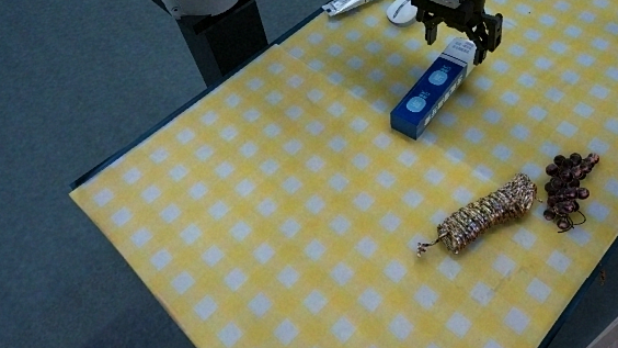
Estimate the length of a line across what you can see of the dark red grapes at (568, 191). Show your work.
Real span ≈ 7.0 cm
Edges: (544, 190), (589, 193)
Span in pixels = √((589 - 544)² + (193 - 190)²) = 45 px
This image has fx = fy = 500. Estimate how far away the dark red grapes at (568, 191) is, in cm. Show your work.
Depth = focal length × real span / span in pixels = 500 × 7.0 / 45 = 77.8 cm
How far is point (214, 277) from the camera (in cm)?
74.7
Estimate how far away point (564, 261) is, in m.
0.72
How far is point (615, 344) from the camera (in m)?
0.89
